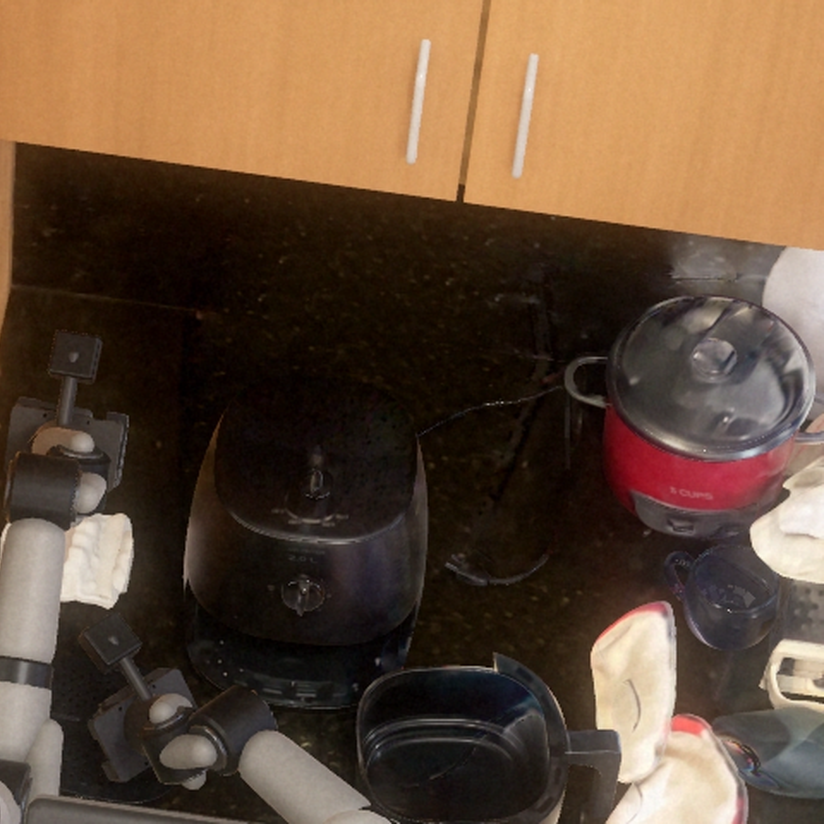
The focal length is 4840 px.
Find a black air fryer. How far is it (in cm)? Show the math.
Pixel: (289, 476)
Edges: (288, 713), (325, 376)
Size in the image = sqrt((325 - 288)**2 + (713 - 376)**2) = 339 px
Physical size ~ 32.0 cm
Distance from the camera = focal length * physical size / size in the image = 4840 * 32.0 / 339 = 456.9 cm
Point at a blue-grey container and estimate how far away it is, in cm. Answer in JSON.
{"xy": [795, 766], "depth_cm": 452.6}
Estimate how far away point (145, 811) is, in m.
3.762
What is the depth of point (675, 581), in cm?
461.5
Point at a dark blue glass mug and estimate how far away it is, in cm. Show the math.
Pixel: (739, 615)
Edges: (721, 544), (721, 650)
Size in the image = 650 - 544 = 106 px
Physical size ~ 10.1 cm
Distance from the camera = focal length * physical size / size in the image = 4840 * 10.1 / 106 = 461.2 cm
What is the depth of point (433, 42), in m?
4.066
